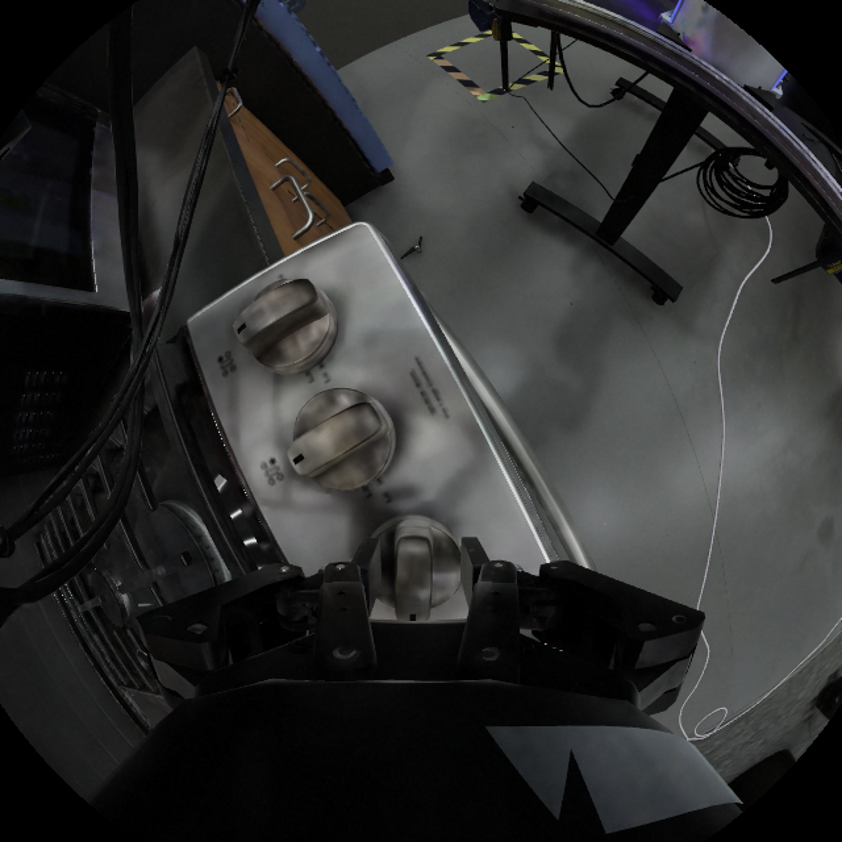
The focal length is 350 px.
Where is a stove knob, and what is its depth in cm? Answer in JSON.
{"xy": [337, 447], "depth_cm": 14.1}
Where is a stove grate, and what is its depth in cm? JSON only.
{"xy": [171, 379], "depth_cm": 17.0}
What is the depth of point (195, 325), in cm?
18.2
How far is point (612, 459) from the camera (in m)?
0.993
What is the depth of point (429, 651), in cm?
6.2
